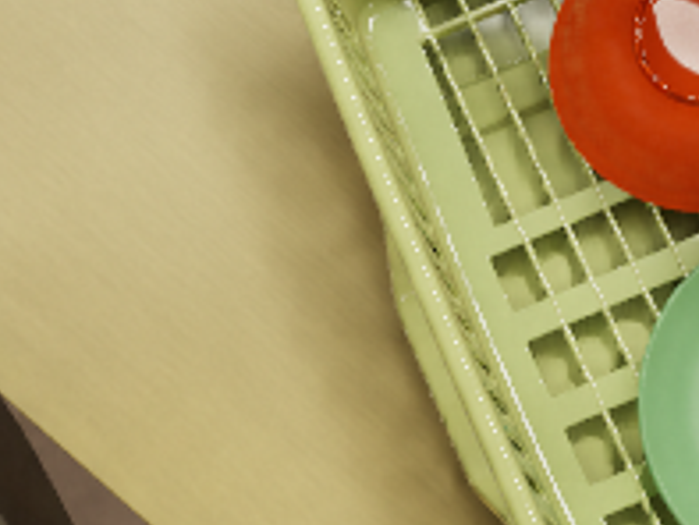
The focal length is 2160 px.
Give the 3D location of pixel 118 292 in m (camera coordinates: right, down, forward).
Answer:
(-0.118, 0.015, 1.106)

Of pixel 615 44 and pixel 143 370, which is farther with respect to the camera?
pixel 143 370

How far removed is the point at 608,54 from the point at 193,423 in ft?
0.913

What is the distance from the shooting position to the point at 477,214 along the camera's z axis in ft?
3.408

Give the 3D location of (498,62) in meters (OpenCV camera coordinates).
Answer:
(0.074, -0.100, 1.075)

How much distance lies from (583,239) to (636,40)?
0.108 m

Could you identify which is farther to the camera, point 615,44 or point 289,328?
point 289,328

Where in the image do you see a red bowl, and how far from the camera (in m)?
[686,33], 0.999 m

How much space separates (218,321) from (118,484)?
3.76 inches

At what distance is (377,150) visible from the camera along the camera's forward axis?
2.981 feet

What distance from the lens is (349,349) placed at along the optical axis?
3.560ft

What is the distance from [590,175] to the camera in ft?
3.398

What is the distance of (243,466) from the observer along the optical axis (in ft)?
3.536

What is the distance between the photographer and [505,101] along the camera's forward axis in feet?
3.443

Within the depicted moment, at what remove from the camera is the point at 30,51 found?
1.143m

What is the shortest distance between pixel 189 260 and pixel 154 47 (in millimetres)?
117

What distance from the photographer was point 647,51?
1.000 metres
